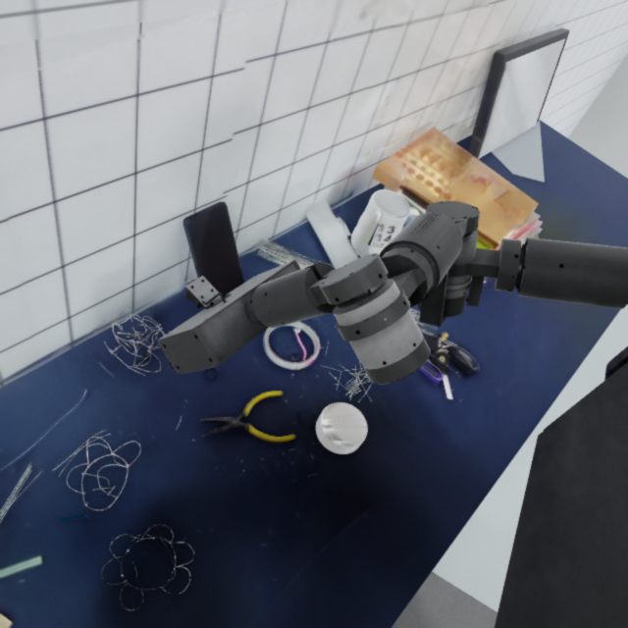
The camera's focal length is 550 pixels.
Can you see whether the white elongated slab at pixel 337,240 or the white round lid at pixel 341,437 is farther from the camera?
The white elongated slab.

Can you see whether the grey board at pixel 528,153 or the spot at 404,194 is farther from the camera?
The grey board at pixel 528,153.

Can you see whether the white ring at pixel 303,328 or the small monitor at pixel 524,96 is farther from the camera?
The small monitor.

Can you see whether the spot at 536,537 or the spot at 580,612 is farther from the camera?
The spot at 536,537.

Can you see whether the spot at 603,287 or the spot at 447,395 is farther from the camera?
The spot at 447,395.

